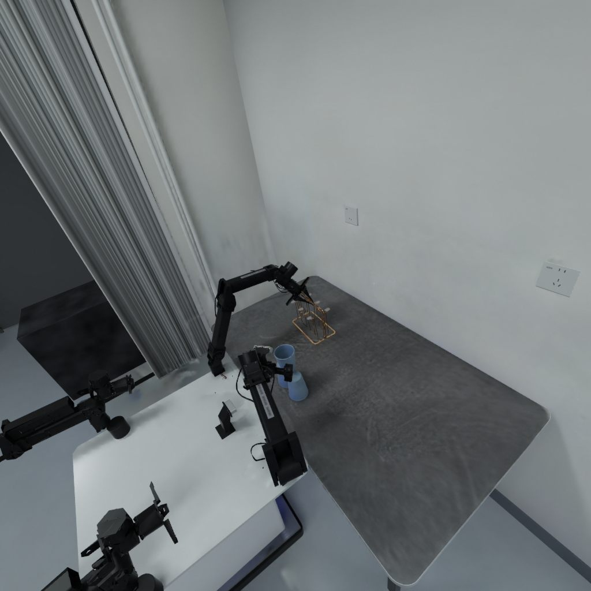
camera to the gold wire cup holder located at (x=310, y=318) distance pls Approx. 1441 mm
Has the spot at (x=261, y=176) got more than 3000 mm of space between it and the camera? (Y/N) N
The spot at (x=307, y=437) vs the spot at (x=522, y=86), which is nearer the lens? The spot at (x=522, y=86)
Tell me the distance from the viewpoint to the spot at (x=314, y=282). Approx. 2001 mm
The gold wire cup holder located at (x=310, y=318) to the spot at (x=307, y=437), how far? Approx. 516 mm
I'd like to know which is nearer the camera: the spot at (x=549, y=238) or the spot at (x=299, y=434). The spot at (x=549, y=238)
Kindly provide the distance between the spot at (x=261, y=176) and the spot at (x=522, y=86). Approx. 1608 mm
Along the viewing direction, how far away is the spot at (x=556, y=451)? Approx. 1132 mm
